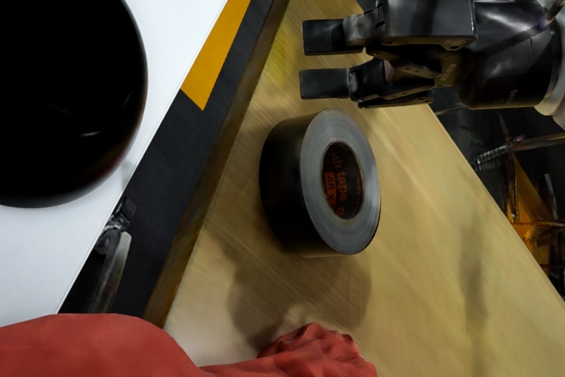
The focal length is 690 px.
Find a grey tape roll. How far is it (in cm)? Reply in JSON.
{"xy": [300, 174], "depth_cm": 62.3}
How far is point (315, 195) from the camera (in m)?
0.64
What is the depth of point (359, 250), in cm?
68.5
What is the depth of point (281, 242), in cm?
66.1
